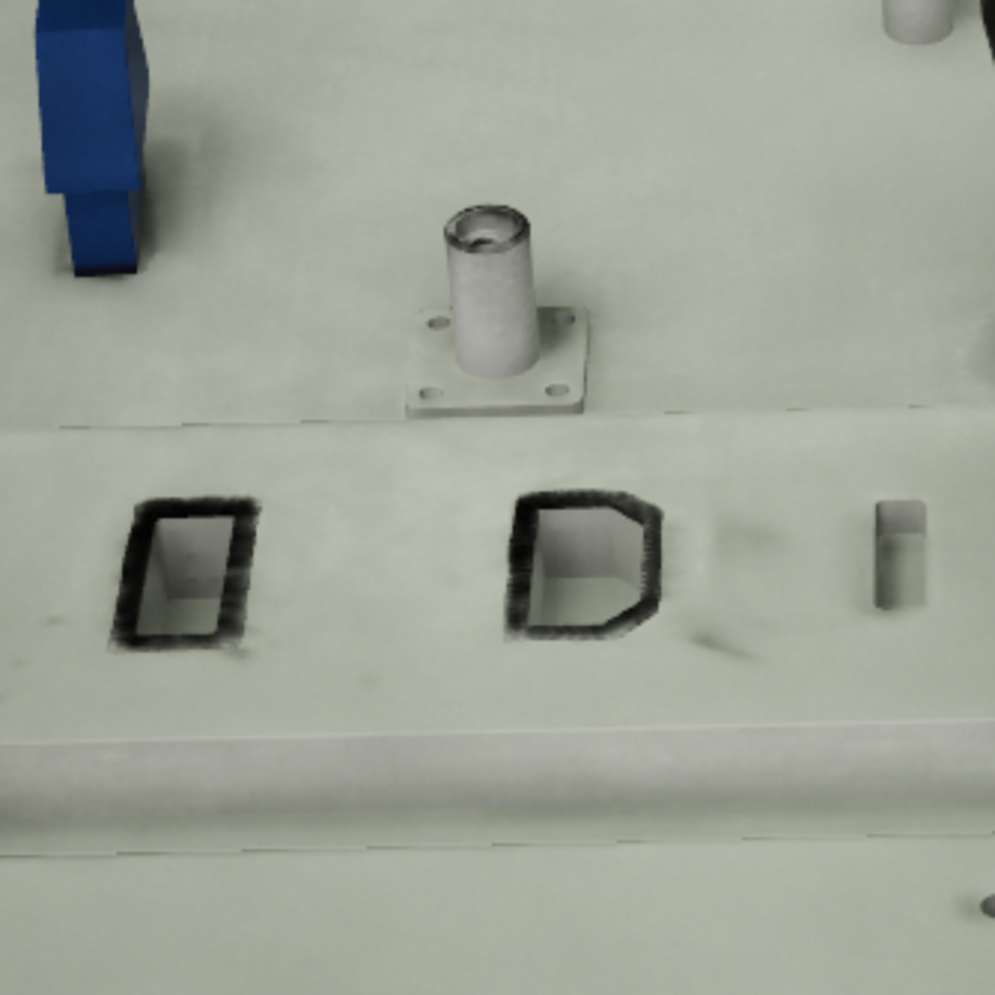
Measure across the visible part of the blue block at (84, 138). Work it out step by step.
Real size ≈ 1.1 cm
Edges: (41, 138), (145, 138)
Size in the image = 145 − 41 = 104 px
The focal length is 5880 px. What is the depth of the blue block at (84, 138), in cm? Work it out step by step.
Distance from the camera = focal length × real size / size in the image = 5880 × 1.1 / 104 = 62.2 cm
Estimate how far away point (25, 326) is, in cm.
59.0
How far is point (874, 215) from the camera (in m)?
0.60
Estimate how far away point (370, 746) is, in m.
0.52
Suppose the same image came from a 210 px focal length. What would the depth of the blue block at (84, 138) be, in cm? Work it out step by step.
Distance from the camera = focal length × real size / size in the image = 210 × 1.1 / 104 = 2.2 cm
